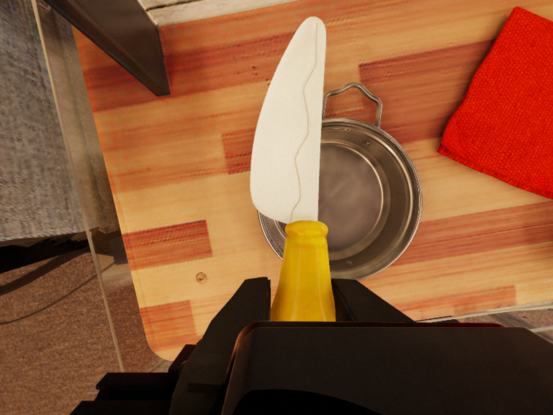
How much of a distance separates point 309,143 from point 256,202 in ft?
0.095

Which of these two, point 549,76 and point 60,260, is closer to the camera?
point 549,76

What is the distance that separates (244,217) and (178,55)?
0.121m

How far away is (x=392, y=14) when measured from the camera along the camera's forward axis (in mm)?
145

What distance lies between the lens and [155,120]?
6.03 inches

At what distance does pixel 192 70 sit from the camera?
15.0 cm

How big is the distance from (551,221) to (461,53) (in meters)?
0.138

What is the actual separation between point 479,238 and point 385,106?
0.395 ft

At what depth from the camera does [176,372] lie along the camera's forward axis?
1.76 inches

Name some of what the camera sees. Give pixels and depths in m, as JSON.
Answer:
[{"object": "toy knife", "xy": [293, 147], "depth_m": 0.079}]

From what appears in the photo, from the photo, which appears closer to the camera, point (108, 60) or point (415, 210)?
point (415, 210)

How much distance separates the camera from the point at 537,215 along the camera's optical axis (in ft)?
0.516

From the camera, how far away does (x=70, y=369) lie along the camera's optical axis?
0.744 meters

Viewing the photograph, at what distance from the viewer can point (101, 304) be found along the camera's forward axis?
28.38 inches

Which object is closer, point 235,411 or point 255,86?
point 235,411

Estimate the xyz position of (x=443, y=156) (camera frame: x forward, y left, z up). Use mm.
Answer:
(154, -119, 36)

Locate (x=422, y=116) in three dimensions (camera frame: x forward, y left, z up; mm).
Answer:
(151, -103, 64)

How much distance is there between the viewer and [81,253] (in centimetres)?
68.3
